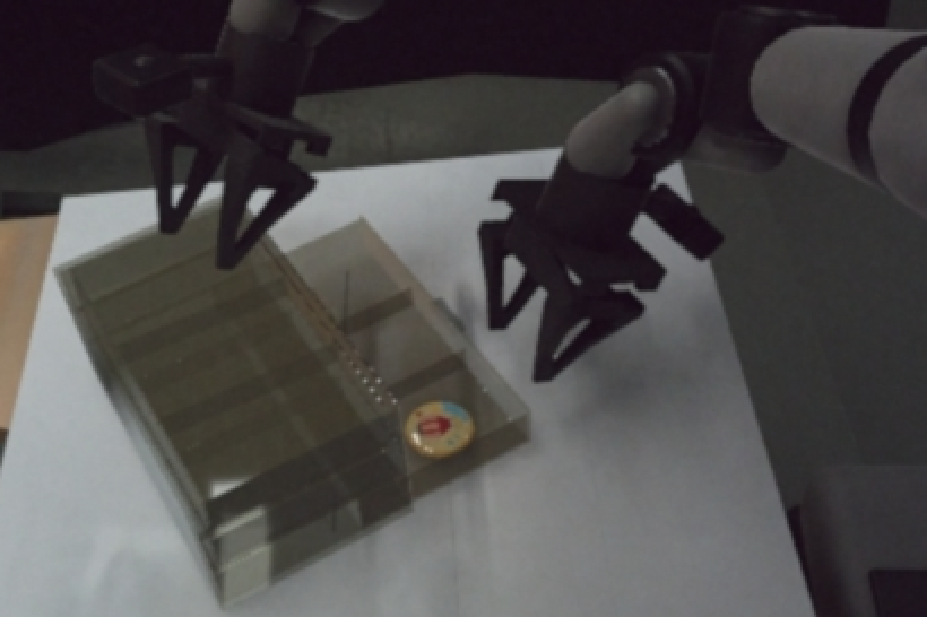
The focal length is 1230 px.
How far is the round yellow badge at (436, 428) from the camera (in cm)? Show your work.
Physical span ≈ 4.3 cm
Edges: (409, 442), (467, 413)
Apparent span = √((467 - 409)² + (442 - 413)²) = 65 px
Depth = focal length · physical span / apparent span = 1230 · 4.3 / 65 = 81.4 cm
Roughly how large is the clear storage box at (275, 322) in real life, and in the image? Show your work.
Physical span ≈ 24.9 cm
Edges: (210, 199), (384, 526)
Apparent span = √((384 - 210)² + (526 - 199)²) = 370 px
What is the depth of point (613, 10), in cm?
187.8
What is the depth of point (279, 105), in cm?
74.7
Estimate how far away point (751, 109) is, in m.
0.595
